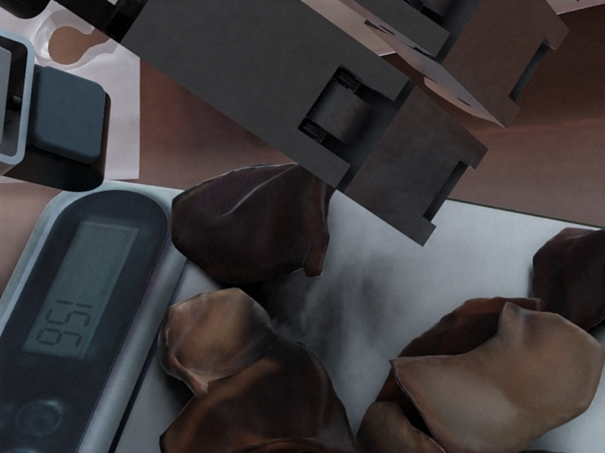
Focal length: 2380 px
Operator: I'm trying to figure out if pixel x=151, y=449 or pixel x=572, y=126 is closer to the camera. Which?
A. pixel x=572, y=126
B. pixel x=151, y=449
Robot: B.
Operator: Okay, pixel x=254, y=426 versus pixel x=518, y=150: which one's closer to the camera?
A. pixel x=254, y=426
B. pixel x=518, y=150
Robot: A.
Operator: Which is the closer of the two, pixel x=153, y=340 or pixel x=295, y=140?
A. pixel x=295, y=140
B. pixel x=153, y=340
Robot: A.
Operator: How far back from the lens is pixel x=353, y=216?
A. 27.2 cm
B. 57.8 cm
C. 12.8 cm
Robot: B.
